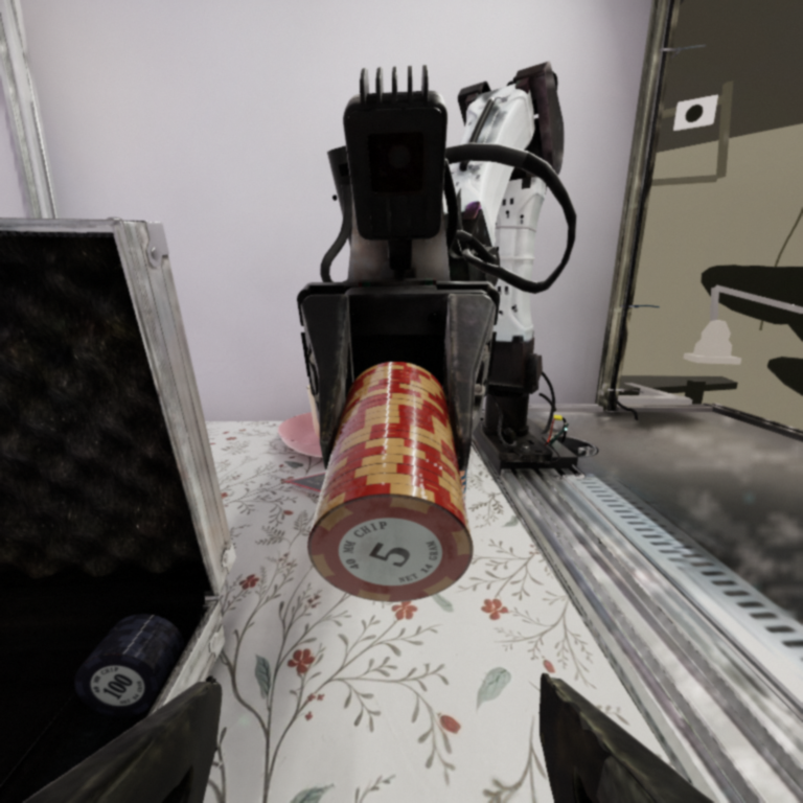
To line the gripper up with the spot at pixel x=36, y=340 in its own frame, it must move 0.081 meters up.
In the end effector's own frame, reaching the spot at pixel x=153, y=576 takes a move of 0.152 meters left, 0.063 meters down and 0.152 meters forward.
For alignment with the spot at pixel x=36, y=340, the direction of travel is left.
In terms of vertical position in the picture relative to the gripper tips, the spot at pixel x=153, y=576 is further up.
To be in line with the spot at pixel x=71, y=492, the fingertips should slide 0.186 meters left.
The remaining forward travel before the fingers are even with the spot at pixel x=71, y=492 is 0.139 meters.
